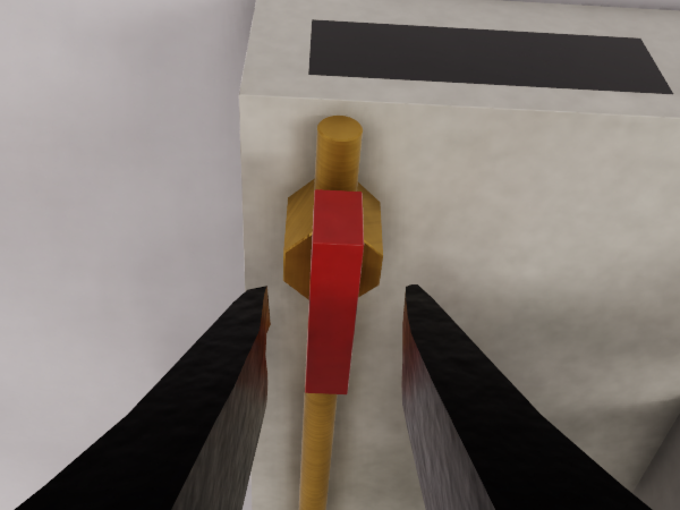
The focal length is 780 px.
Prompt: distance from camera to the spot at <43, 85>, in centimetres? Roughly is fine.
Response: approximately 19 cm

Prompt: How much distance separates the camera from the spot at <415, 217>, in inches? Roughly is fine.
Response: approximately 6 in

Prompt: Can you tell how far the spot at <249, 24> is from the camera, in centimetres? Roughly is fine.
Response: approximately 18 cm

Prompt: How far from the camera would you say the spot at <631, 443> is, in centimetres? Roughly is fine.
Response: approximately 21 cm

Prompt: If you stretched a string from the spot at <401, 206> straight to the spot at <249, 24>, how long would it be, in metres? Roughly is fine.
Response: approximately 0.06 m

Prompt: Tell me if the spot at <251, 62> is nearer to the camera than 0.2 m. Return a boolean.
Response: true

